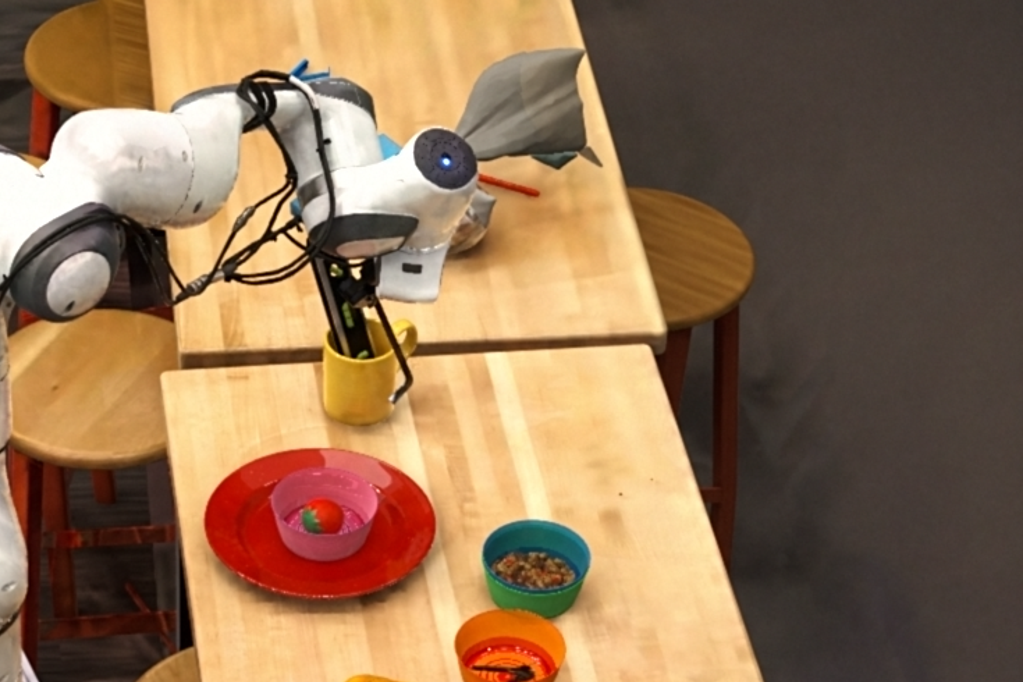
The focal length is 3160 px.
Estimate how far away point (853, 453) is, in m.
5.20
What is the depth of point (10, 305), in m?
2.98
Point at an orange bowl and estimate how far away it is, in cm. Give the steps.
Position in the image: (510, 649)
Edge pixels: (457, 659), (563, 659)
Span in the image = 563 − 457 = 106 px
Actual span ≈ 11.2 cm
Distance from the camera = focal length × actual span ÷ span in the image = 3160 × 11.2 ÷ 106 = 333.9 cm
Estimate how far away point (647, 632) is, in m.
3.43
